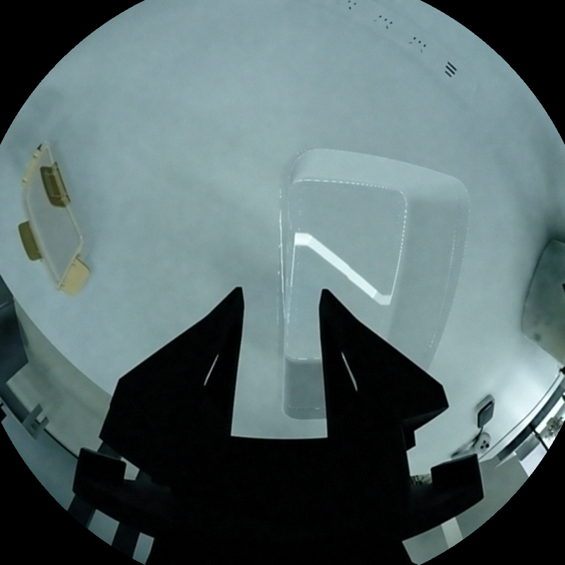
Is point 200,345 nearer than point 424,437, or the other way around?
point 200,345

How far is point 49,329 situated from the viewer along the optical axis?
0.20 meters

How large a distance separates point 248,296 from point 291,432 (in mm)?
208

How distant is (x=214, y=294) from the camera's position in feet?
0.59

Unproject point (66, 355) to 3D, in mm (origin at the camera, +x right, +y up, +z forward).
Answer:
(-365, -124, 220)

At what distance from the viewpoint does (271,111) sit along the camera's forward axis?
5.13 inches

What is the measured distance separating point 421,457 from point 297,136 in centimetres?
63.4

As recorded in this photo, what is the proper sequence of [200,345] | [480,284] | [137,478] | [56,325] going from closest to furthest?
1. [200,345]
2. [480,284]
3. [56,325]
4. [137,478]

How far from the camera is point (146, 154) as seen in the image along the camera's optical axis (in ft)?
0.45

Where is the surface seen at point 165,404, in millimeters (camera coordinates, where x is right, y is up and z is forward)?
(-25, -26, 37)

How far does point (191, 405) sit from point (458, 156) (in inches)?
10.23

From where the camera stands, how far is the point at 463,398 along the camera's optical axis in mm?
243

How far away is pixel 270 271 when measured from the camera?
17.2 centimetres

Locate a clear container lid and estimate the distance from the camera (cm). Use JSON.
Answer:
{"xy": [62, 225], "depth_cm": 13.8}

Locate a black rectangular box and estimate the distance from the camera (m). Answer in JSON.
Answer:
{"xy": [486, 409], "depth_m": 0.239}

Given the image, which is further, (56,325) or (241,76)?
(56,325)

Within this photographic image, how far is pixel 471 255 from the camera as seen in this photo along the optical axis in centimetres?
16.5

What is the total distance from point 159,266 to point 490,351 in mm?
447

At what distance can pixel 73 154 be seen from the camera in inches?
5.03
